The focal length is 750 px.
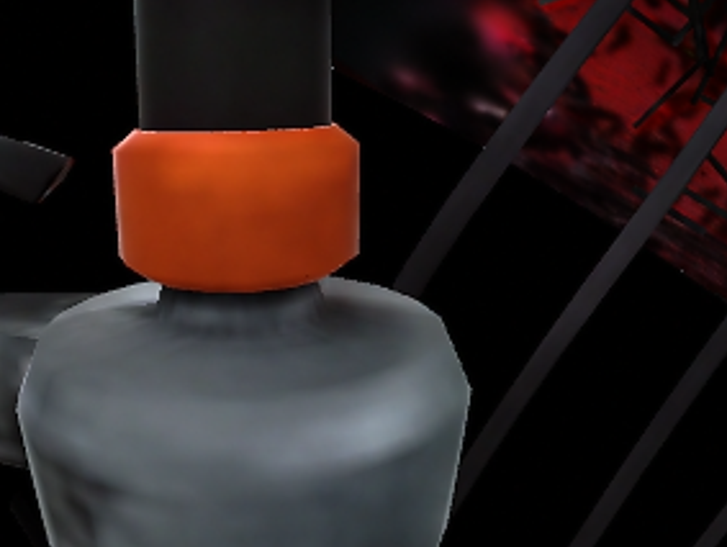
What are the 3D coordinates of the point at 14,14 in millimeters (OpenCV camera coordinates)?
(-90, -73, 179)

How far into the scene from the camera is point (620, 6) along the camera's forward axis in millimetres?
183

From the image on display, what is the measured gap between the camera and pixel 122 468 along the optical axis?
0.06 meters

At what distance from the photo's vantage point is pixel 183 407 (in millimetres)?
64

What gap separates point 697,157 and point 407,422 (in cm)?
15.3

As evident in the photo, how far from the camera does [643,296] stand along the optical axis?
0.647ft

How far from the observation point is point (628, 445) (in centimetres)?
20.6

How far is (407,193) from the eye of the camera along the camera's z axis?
19.1 centimetres

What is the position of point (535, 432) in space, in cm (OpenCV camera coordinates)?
(4.9, 4.3, 20.5)

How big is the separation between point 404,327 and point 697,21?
0.69 m

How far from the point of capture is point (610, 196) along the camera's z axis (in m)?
0.70

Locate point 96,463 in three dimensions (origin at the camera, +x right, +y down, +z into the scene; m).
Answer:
(-0.024, 0.017, 0.064)

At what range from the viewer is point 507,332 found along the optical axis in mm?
199

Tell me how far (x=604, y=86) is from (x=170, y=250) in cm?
67.6

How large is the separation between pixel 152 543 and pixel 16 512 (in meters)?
0.17

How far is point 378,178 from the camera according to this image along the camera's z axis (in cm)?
19.0
